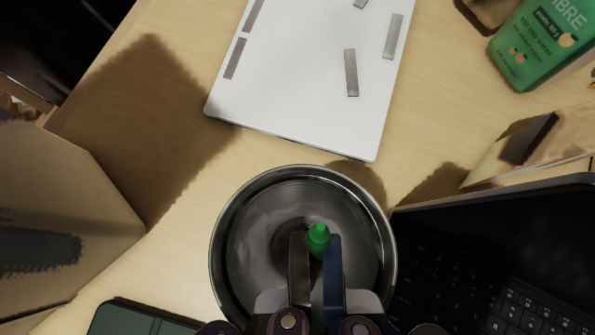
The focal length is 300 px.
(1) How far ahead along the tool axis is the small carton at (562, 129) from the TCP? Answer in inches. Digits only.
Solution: 5.2
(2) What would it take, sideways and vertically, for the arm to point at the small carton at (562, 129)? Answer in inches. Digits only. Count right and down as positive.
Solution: (8.2, -0.3)
